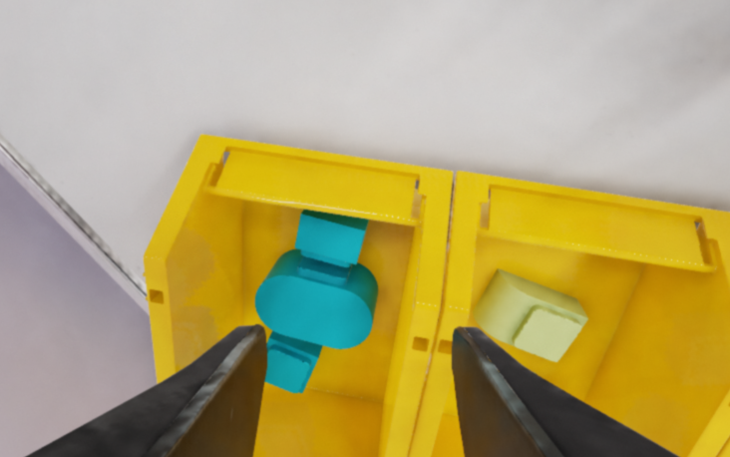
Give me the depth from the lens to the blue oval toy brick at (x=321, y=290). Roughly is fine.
Approx. 22 cm.
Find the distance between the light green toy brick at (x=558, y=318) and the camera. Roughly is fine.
Approx. 22 cm.
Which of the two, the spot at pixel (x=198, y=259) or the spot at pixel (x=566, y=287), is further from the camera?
The spot at pixel (x=566, y=287).
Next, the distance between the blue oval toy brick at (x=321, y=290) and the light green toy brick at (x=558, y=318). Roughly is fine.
Approx. 12 cm.
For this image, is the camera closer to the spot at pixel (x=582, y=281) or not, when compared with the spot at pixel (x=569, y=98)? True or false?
False.
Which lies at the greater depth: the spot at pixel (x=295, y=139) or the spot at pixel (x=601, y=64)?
The spot at pixel (x=295, y=139).
